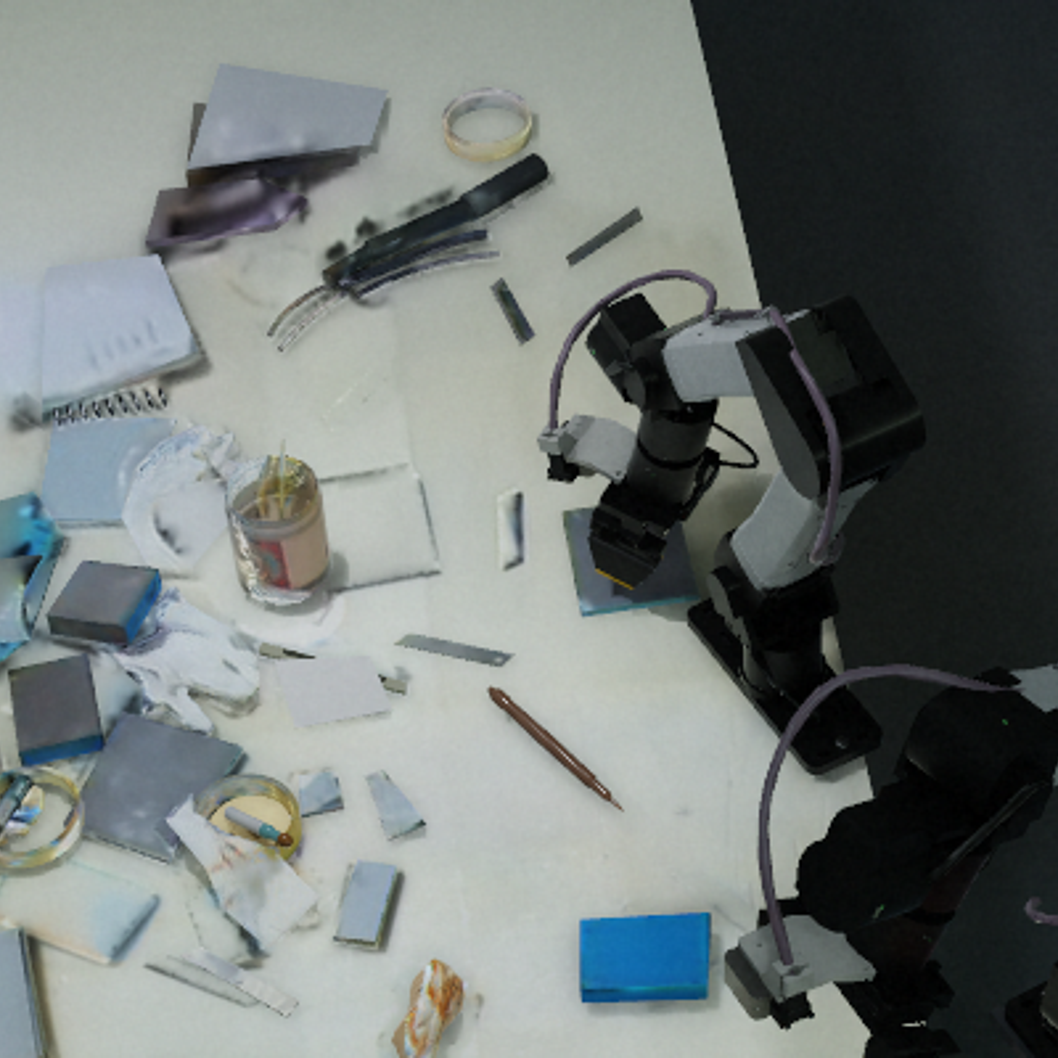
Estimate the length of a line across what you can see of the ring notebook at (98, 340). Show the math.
Real size ~ 13.4 cm
Edges: (42, 347), (189, 330)
Apparent size = sqrt((189 - 42)**2 + (347 - 330)**2) = 148 px
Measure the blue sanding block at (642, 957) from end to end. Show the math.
Real size ~ 9.6 cm
Edges: (579, 957), (708, 957)
Apparent size = 708 - 579 = 129 px
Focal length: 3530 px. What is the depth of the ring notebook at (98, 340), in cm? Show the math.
Depth = focal length * real size / apparent size = 3530 * 13.4 / 148 = 319.6 cm
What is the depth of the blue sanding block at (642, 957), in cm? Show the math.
Depth = focal length * real size / apparent size = 3530 * 9.6 / 129 = 262.7 cm
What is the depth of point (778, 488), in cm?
262.1
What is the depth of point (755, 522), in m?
2.689
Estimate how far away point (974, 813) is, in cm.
210.9
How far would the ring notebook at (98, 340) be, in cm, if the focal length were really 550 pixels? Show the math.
Depth = focal length * real size / apparent size = 550 * 13.4 / 148 = 49.8 cm
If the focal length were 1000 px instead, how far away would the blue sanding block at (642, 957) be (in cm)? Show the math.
Depth = focal length * real size / apparent size = 1000 * 9.6 / 129 = 74.4 cm
